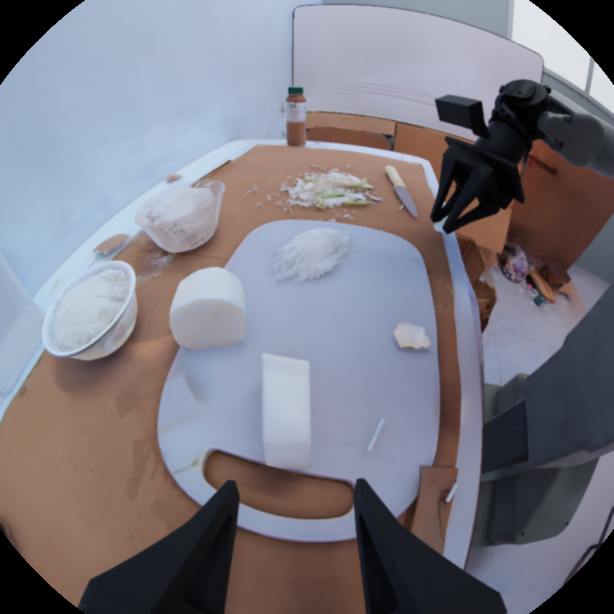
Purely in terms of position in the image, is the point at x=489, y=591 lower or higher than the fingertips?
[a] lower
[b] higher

a

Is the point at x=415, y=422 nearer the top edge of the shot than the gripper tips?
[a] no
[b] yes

b

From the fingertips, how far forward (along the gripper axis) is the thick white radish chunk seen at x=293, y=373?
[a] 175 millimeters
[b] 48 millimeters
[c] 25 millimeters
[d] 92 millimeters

b

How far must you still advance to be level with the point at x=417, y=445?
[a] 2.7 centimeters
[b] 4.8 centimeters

b

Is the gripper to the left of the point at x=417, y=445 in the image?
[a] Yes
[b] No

a

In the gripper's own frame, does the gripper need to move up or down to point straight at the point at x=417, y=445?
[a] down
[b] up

a

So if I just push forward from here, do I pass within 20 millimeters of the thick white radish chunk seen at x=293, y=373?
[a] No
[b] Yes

a

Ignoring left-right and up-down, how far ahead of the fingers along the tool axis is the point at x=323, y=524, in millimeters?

10 millimeters

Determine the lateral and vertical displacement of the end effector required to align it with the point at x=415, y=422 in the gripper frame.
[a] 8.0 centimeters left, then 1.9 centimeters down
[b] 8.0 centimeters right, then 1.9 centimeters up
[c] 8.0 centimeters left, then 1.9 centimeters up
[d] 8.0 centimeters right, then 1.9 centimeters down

d

